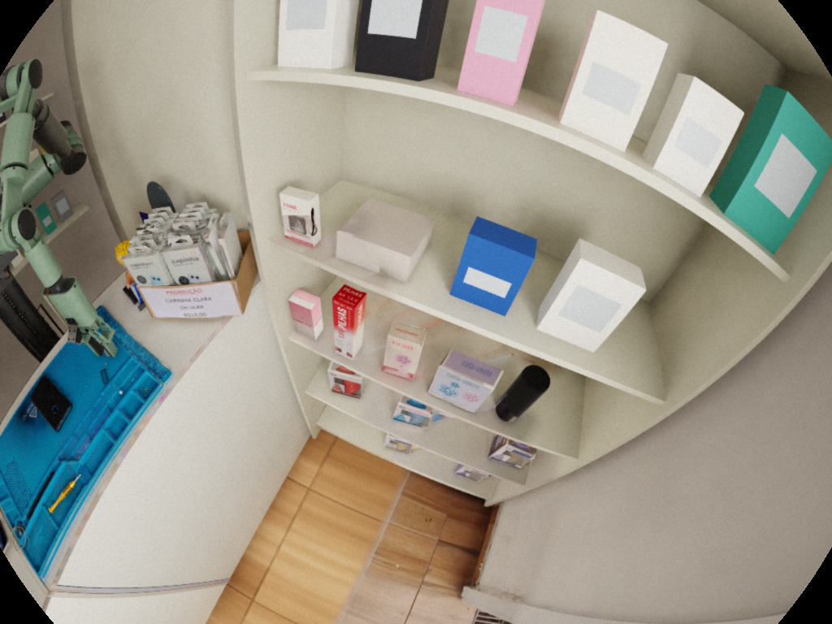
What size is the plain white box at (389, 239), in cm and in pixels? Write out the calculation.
Physical span ≈ 15.7 cm
Endpoints: (344, 222), (423, 252)
Span in the image = √((423 − 344)² + (252 − 222)²) = 85 px
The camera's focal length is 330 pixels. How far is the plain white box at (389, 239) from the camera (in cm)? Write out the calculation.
Distance from the camera = focal length × physical span ÷ span in the image = 330 × 15.7 ÷ 85 = 61.0 cm
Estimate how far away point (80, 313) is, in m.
0.371
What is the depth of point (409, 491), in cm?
136.8
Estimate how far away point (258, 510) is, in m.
1.093
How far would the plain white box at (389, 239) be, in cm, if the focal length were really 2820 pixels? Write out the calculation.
Distance from the camera = focal length × physical span ÷ span in the image = 2820 × 15.7 ÷ 85 = 520.9 cm
